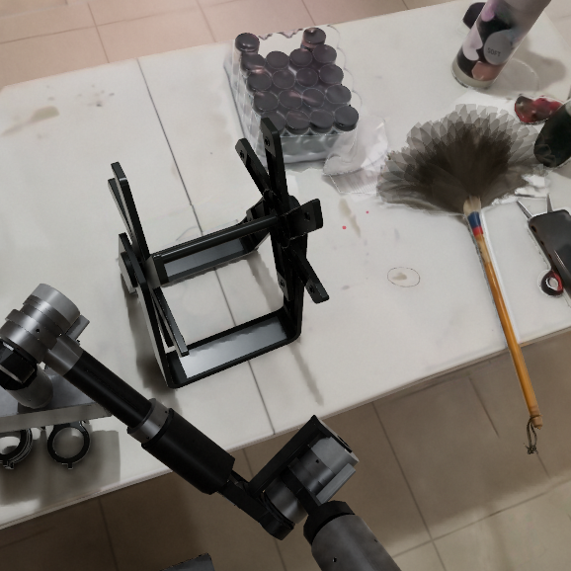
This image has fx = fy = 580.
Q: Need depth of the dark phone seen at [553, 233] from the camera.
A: The dark phone seen at [553, 233] lies at roughly 1.089 metres from the camera.
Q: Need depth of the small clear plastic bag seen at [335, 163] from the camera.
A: The small clear plastic bag seen at [335, 163] lies at roughly 1.083 metres from the camera.
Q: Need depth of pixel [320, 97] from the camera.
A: Pixel [320, 97] lies at roughly 1.039 metres from the camera.
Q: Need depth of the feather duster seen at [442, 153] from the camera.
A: The feather duster seen at [442, 153] lies at roughly 1.053 metres from the camera.
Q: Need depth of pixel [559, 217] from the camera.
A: Pixel [559, 217] lies at roughly 1.106 metres from the camera.
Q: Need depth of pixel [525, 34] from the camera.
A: Pixel [525, 34] lies at roughly 1.109 metres from the camera.
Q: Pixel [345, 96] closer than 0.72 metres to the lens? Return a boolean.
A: false
